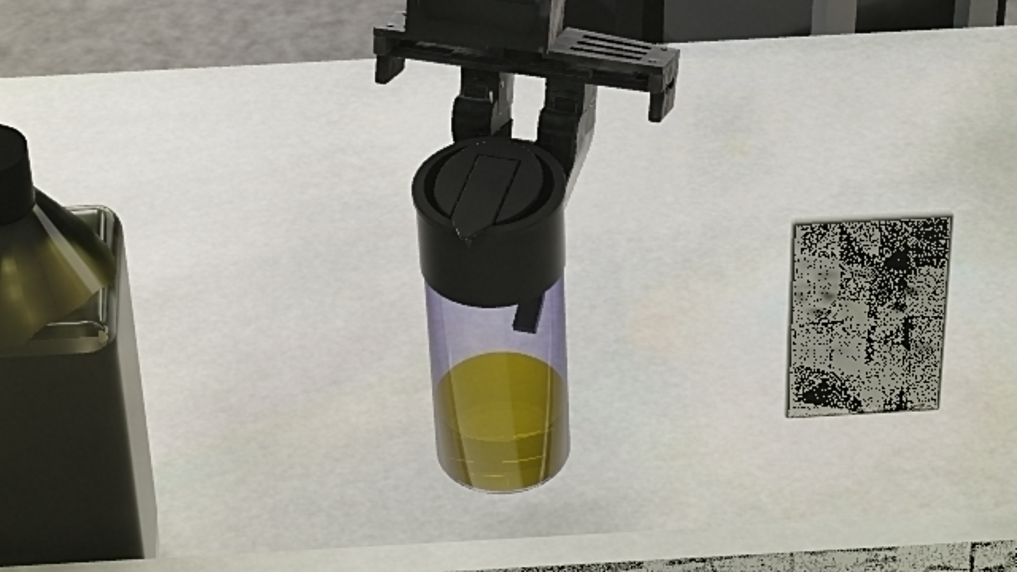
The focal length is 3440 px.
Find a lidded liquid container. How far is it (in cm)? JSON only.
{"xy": [510, 404], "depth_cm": 170.6}
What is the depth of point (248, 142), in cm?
205.5
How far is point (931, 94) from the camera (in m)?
2.075
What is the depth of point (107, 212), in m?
1.637
